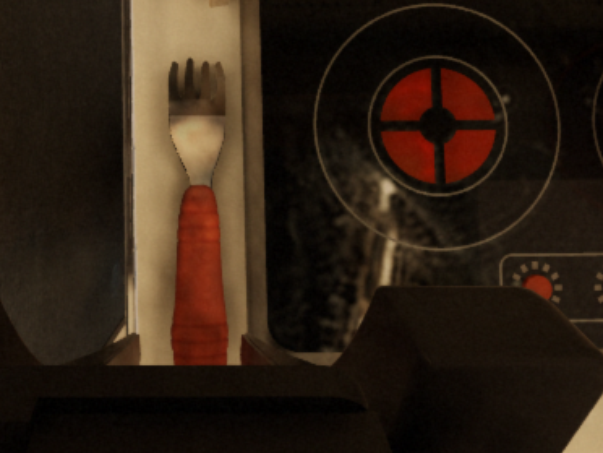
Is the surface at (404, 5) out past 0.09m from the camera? yep
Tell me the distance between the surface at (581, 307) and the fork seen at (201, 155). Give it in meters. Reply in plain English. 0.173m
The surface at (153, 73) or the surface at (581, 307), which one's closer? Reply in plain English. The surface at (153, 73), by the look of it.
